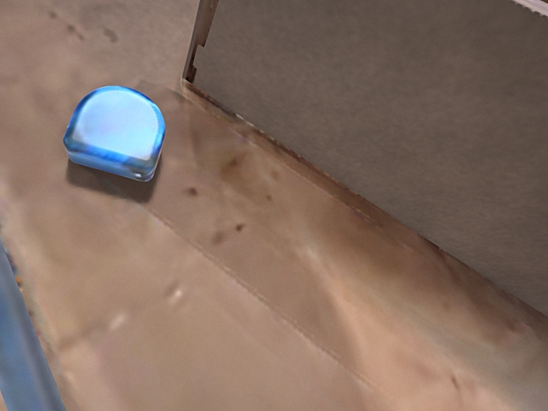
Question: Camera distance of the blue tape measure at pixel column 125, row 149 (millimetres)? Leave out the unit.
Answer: 248

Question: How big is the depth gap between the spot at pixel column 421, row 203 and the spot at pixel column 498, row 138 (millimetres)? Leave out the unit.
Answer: 97

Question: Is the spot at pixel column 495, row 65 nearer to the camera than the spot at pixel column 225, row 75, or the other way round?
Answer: spot at pixel column 495, row 65

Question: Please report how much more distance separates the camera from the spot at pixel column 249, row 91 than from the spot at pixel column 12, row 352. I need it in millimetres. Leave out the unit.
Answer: 88

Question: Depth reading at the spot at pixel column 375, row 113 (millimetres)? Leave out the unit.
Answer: 266

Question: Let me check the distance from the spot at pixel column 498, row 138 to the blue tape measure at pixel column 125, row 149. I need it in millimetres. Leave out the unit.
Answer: 272

